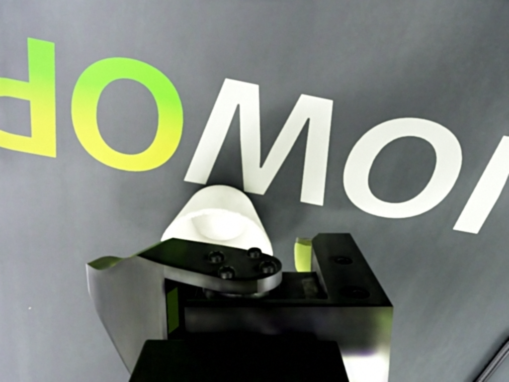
1. In the end effector's frame, what is the left/right and up/down move toward the black cable (centimeters)? Reply in plain English.
Move 10.9 centimeters to the right and 7.7 centimeters down.
2. Gripper pointing at the point at x=308, y=194 with under 1 centimeter of offset from its axis? True or false?
false
3. How far left or right should I steer the arm to line up with the point at x=50, y=349 (centimeters)? Reply in plain English.
Something like 9.2 centimeters to the left.
4. sideways + vertical offset from gripper axis to the point at x=307, y=154
Use centimeters. Reply in plain English.
I'd say 1.9 centimeters to the right and 2.8 centimeters up.
5. How far must the end effector move forward until its tips are level with the black cable (centimeters)? Reply in plain English.
Estimated 4.2 centimeters.
6. How far is the point at x=307, y=154 in front of your fingers, counting only the gripper's forward direction (centimeters)? Reply in plain English.
That'd be 1.3 centimeters.
7. Gripper frame: the point at x=50, y=349's up/down offset from the tool axis (centimeters)? Reply in plain English.
That's 6.8 centimeters down, gripper frame.
8. Teleop check — nudging the hand 5.8 centimeters forward, would it still be short of the point at x=50, y=349? True or false?
false
